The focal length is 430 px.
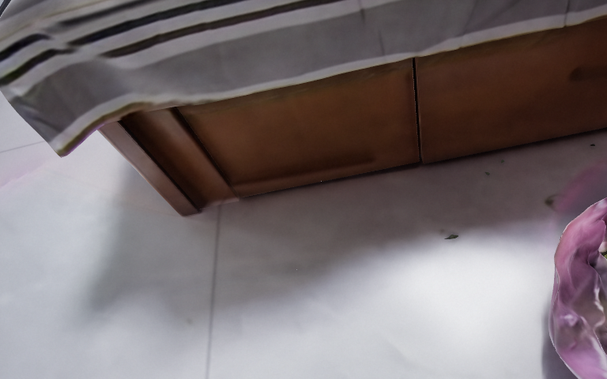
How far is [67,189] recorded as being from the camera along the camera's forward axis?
3.100ft

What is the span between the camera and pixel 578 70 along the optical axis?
58.3 cm

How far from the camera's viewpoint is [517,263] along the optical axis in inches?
23.86

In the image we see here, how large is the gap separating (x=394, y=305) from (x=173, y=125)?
0.416 metres

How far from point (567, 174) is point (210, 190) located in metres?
0.585

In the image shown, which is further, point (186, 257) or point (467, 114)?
point (186, 257)

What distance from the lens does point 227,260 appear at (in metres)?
0.735

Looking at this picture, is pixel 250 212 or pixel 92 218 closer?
pixel 250 212

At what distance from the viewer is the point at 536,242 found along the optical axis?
2.018 ft

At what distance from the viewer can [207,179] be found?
738mm

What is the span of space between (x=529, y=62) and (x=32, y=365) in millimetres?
900

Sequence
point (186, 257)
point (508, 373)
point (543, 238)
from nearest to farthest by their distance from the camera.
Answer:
1. point (508, 373)
2. point (543, 238)
3. point (186, 257)

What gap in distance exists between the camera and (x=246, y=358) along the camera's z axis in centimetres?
63.1

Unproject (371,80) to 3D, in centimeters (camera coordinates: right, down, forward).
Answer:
(9.4, -14.9, 58.6)

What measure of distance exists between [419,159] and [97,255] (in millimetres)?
626

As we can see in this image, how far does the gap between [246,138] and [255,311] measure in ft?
0.889

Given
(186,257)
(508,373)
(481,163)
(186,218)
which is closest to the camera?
(508,373)

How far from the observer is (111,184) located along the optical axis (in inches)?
36.12

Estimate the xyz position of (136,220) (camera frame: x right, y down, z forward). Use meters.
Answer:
(-0.329, 0.061, 0.841)

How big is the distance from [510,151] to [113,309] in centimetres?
72.4

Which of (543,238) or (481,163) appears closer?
(543,238)

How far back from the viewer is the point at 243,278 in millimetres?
707

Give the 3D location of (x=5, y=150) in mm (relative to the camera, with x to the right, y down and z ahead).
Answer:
(-760, -100, 1092)
